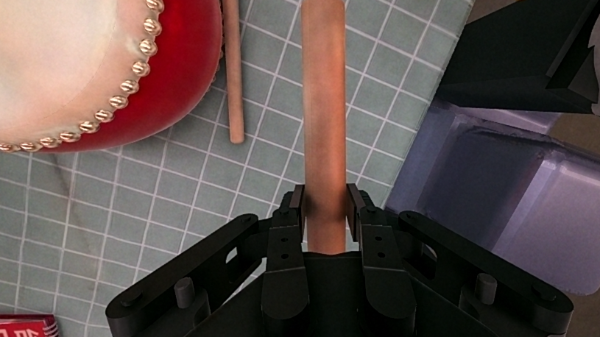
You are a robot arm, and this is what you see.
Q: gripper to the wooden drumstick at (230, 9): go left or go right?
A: Left.
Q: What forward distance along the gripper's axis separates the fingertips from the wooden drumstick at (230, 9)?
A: 0.117 m.
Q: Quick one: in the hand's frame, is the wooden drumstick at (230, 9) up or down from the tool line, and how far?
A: Up: 0.157 m.
